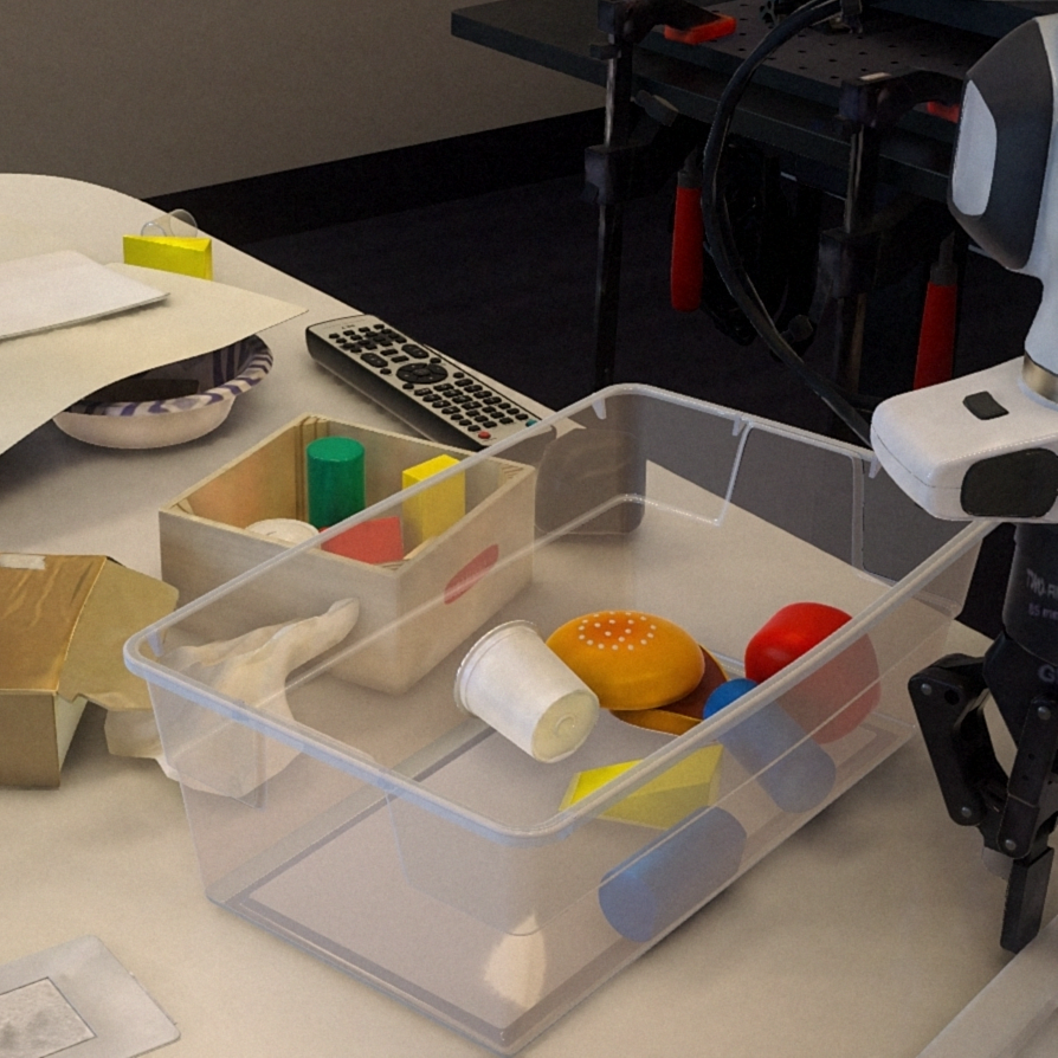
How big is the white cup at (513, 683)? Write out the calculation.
True size ≈ 6.3 cm
Edge pixels: (474, 644), (578, 748)
Size in pixels = √((578 - 474)² + (748 - 644)²) = 147 px
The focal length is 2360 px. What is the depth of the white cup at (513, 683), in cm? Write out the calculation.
Depth = focal length · true size / size in pixels = 2360 · 6.3 / 147 = 101.1 cm
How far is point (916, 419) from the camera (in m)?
0.787
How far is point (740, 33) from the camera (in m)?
1.467
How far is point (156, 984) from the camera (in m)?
0.876
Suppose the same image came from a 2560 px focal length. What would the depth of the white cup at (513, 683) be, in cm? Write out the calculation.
Depth = focal length · true size / size in pixels = 2560 · 6.3 / 147 = 109.7 cm
